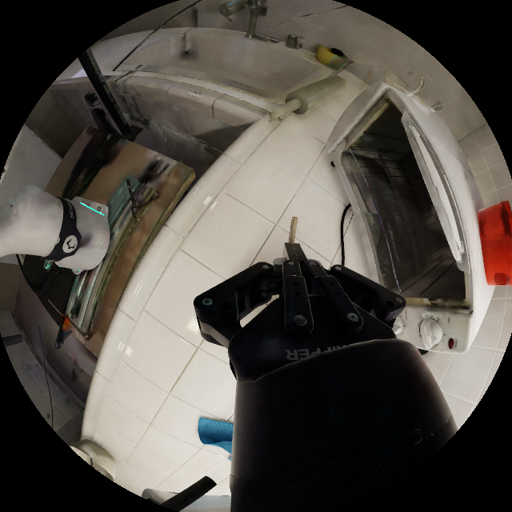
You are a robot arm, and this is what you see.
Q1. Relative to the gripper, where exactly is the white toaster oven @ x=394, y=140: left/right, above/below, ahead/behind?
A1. 13.7cm to the right, 13.4cm up, 4.4cm forward.

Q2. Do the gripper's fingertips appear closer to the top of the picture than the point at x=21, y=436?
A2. Yes.

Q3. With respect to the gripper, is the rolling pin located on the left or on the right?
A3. Right.

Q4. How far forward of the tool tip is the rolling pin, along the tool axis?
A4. 24.3cm.

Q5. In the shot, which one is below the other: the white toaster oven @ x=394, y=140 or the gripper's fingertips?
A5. The gripper's fingertips.

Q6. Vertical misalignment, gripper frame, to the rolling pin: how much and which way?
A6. 23.1cm up.

